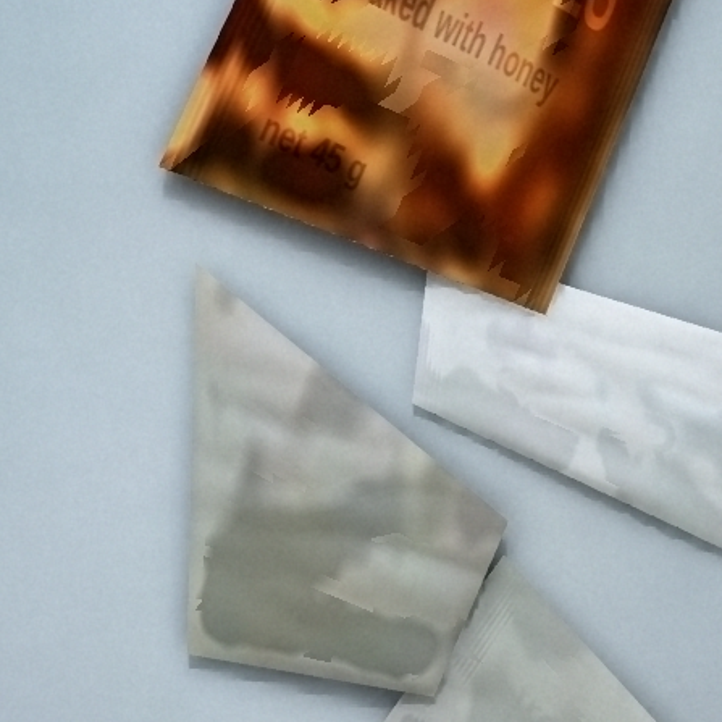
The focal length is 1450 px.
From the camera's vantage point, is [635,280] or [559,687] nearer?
[559,687]

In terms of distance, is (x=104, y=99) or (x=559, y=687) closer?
(x=559, y=687)

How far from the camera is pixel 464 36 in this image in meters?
0.475

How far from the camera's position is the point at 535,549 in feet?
1.514

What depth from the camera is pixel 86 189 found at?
0.475 meters

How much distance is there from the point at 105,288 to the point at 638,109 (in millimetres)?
187

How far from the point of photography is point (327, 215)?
46.8 cm

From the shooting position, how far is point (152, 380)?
18.29 inches

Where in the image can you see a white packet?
(609, 377)

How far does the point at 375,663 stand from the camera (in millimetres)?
445

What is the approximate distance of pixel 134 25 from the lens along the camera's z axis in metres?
0.486

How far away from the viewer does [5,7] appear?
0.484 meters

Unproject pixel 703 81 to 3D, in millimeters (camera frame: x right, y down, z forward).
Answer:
(116, -95, 494)

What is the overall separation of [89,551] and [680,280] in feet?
0.695

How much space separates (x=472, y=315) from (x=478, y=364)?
0.016 meters

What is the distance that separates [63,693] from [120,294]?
0.127 metres

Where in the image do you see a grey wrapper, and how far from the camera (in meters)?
[299, 582], 0.448 meters

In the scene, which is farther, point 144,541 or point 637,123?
point 637,123

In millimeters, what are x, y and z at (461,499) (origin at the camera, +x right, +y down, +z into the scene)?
(32, 44, 457)
